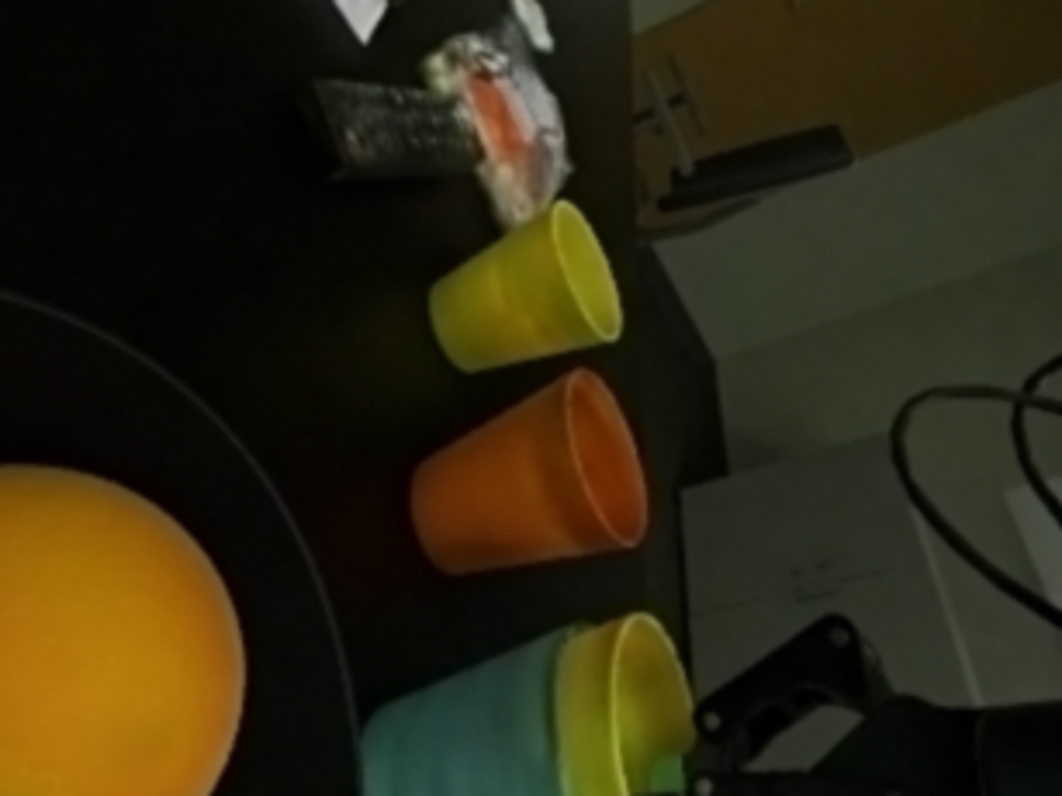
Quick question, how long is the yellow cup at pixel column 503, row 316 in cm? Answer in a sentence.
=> The real-world length of the yellow cup at pixel column 503, row 316 comes to approximately 10.5cm.
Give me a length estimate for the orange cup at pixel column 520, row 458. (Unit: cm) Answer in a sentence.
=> The object referred to as the orange cup at pixel column 520, row 458 is roughly 10.6cm long.
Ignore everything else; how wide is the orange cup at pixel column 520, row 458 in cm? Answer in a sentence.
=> To fit around the orange cup at pixel column 520, row 458, the fingers should spread 6.5cm.
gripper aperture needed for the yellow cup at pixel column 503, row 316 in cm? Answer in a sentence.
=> For the yellow cup at pixel column 503, row 316, the width is 6.3cm.
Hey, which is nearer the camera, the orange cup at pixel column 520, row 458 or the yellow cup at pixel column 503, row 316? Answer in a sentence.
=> Between the orange cup at pixel column 520, row 458 and the yellow cup at pixel column 503, row 316, the one more in the foreground is the orange cup.
